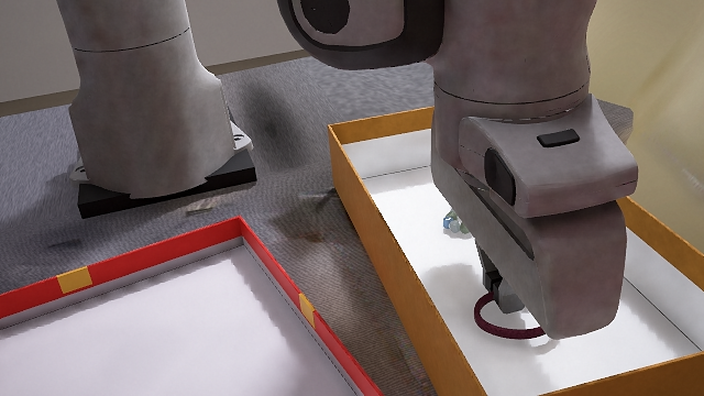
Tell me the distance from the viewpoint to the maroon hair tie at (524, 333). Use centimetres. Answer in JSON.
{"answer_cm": 42.4}

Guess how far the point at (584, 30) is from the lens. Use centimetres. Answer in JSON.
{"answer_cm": 34.3}

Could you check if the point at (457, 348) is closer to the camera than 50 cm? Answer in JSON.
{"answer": true}

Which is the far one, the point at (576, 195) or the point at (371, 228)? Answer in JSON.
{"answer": "point at (371, 228)"}

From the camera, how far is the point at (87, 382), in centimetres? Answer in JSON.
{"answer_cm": 43.4}

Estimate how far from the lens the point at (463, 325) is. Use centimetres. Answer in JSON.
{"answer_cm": 45.3}

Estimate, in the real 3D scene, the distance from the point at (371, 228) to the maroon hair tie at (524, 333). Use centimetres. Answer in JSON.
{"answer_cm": 14.1}

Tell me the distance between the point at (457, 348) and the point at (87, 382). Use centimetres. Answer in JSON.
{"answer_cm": 25.2}

